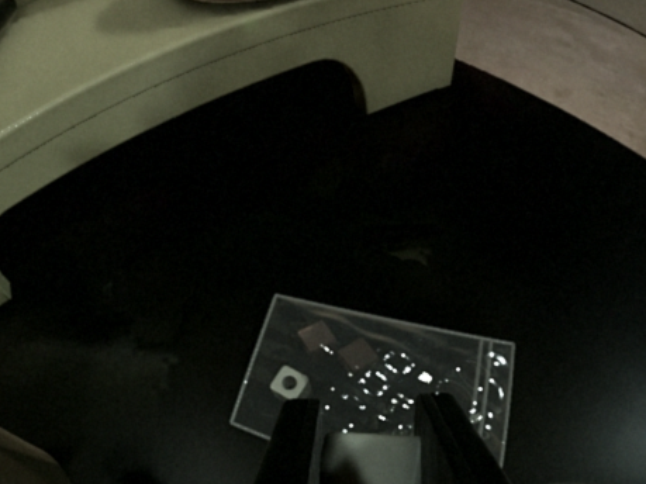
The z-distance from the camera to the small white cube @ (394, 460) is 2 in.
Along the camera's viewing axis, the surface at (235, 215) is 9 in out.
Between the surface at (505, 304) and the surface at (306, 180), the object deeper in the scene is the surface at (306, 180).
